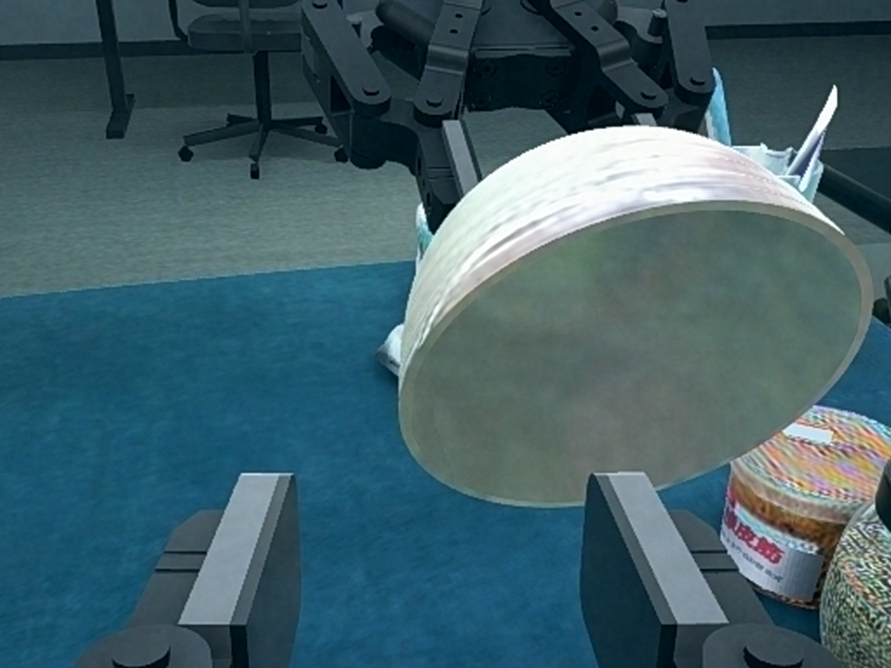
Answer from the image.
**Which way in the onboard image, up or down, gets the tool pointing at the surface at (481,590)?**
down

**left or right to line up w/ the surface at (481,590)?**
right

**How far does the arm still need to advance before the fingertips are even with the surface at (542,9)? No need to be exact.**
9 inches

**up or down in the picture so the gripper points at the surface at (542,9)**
up

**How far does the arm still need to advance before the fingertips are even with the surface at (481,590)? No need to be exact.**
11 inches

